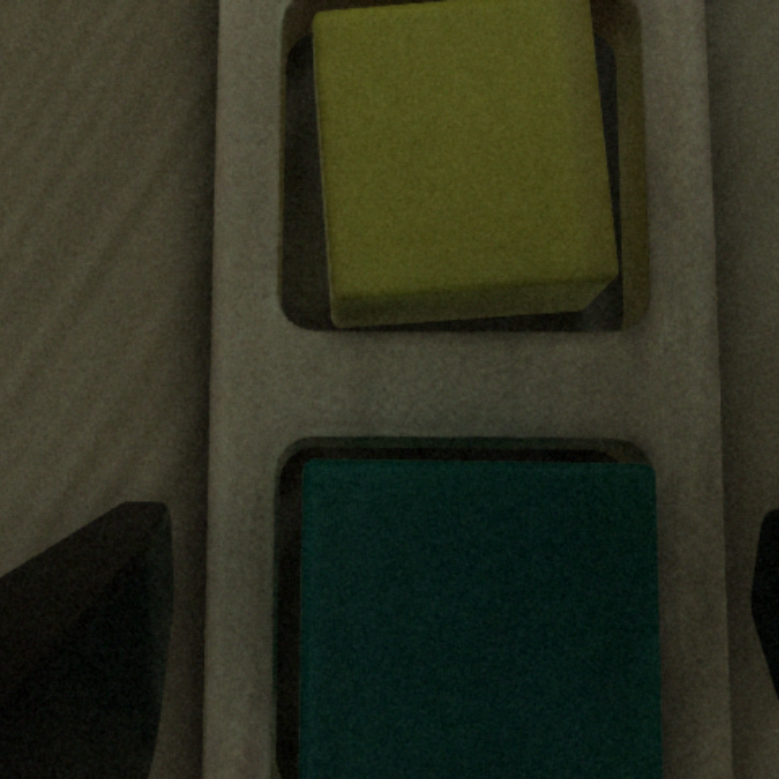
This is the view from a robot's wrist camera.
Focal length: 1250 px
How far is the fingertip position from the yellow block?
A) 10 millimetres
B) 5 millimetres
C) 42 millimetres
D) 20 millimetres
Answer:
C
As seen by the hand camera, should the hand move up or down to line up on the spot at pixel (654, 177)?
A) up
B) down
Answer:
A
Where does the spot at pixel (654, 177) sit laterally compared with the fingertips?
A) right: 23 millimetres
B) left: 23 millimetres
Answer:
A
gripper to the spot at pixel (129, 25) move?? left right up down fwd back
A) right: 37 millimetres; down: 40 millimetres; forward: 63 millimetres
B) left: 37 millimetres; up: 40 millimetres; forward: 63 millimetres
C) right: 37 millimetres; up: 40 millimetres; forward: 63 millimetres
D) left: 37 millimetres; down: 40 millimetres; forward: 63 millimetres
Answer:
B
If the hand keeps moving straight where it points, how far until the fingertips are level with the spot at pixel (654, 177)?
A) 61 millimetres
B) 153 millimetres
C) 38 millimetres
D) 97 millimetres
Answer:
C
